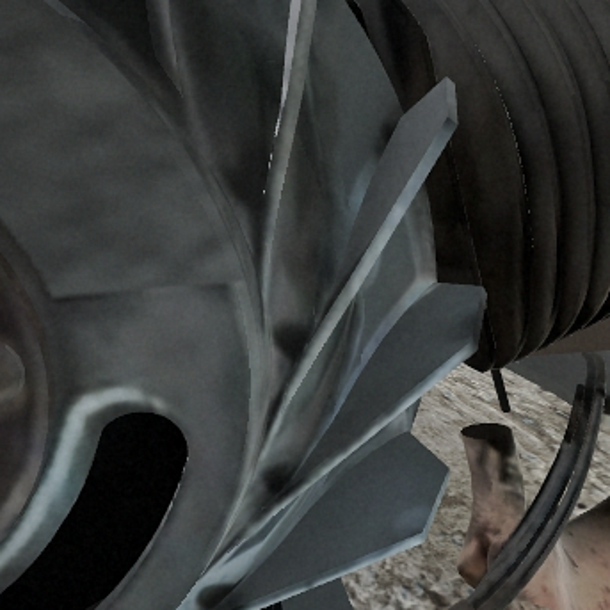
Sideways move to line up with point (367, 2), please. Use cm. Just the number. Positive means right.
+2.3
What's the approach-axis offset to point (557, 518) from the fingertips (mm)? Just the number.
36
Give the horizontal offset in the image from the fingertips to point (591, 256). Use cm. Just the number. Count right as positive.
+7.7
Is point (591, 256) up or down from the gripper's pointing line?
up
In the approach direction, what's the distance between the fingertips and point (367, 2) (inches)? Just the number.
0.2
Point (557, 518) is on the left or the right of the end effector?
right
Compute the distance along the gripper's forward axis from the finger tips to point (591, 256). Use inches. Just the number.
0.2
